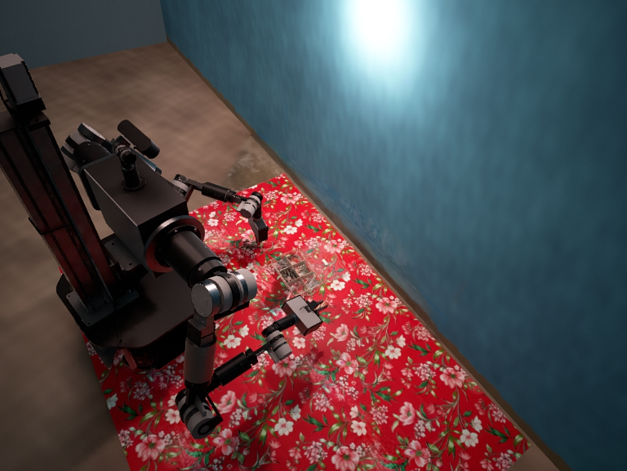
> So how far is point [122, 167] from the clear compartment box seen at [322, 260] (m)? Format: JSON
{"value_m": 1.06}
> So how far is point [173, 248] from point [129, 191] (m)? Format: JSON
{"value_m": 0.24}
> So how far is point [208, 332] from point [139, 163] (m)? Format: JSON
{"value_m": 0.61}
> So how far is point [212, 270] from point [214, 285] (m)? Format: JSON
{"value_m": 0.07}
